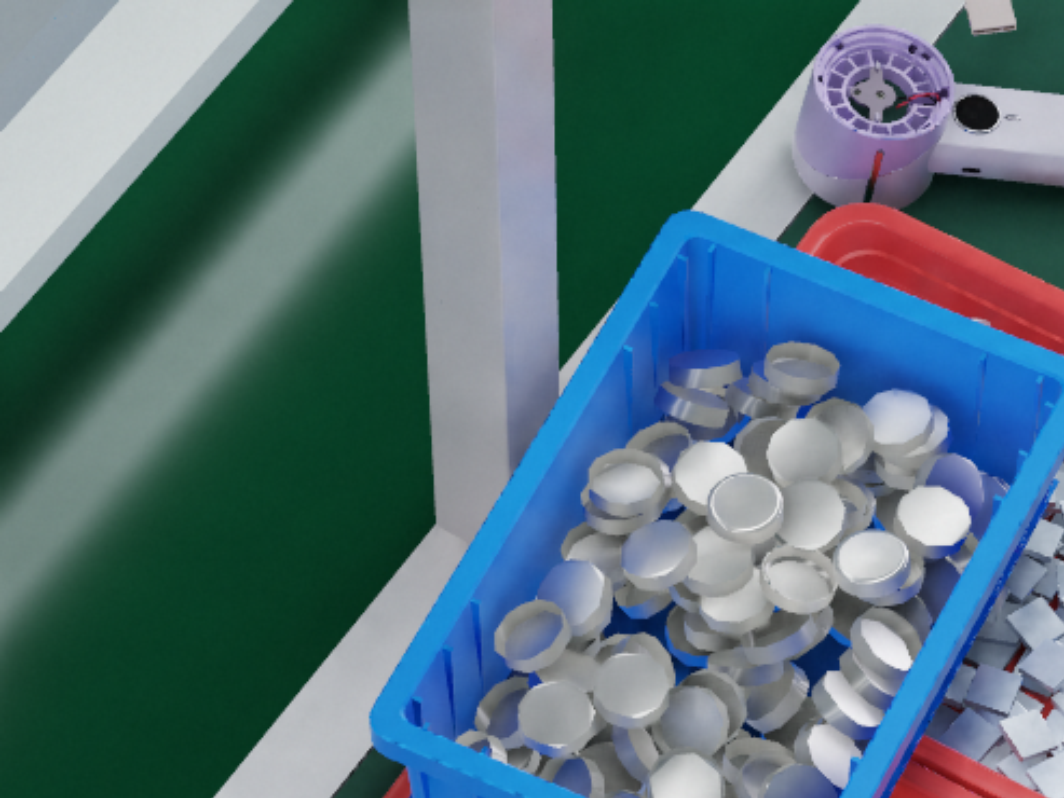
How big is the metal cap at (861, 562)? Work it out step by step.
Real size ≈ 3.2 cm
Edges: (833, 562), (910, 562)
Size in the image = 910 − 833 = 77 px
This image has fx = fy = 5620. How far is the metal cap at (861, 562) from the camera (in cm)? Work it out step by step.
Depth = focal length × real size ÷ size in the image = 5620 × 3.2 ÷ 77 = 233.6 cm
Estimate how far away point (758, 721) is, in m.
2.332
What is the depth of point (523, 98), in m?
2.173
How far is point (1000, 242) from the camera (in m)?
2.529
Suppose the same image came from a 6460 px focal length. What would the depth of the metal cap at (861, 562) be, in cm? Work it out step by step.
Depth = focal length × real size ÷ size in the image = 6460 × 3.2 ÷ 77 = 268.5 cm
